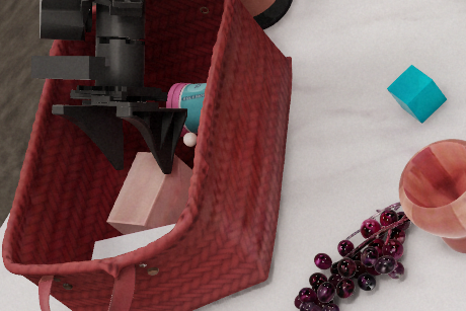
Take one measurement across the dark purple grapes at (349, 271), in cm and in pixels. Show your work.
Physical span ~ 13.6 cm
Edge pixels: (299, 308), (404, 232)
Span in pixels = sqrt((404 - 299)**2 + (308 - 232)**2) = 130 px
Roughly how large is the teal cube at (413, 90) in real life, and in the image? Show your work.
Physical span ~ 5.5 cm
Edge pixels: (399, 76), (434, 111)
Span in pixels = sqrt((434 - 399)**2 + (111 - 76)**2) = 49 px
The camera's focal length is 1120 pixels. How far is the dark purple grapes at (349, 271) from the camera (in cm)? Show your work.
Depth = focal length * physical span / span in pixels = 1120 * 13.6 / 130 = 117.2 cm
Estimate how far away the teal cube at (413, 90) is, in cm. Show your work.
Depth = focal length * physical span / span in pixels = 1120 * 5.5 / 49 = 125.7 cm
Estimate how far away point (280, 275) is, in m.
1.247
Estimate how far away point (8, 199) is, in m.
2.774
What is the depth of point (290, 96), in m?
1.379
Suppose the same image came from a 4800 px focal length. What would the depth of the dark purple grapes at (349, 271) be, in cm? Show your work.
Depth = focal length * physical span / span in pixels = 4800 * 13.6 / 130 = 502.2 cm
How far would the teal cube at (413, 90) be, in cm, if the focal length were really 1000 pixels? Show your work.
Depth = focal length * physical span / span in pixels = 1000 * 5.5 / 49 = 112.2 cm
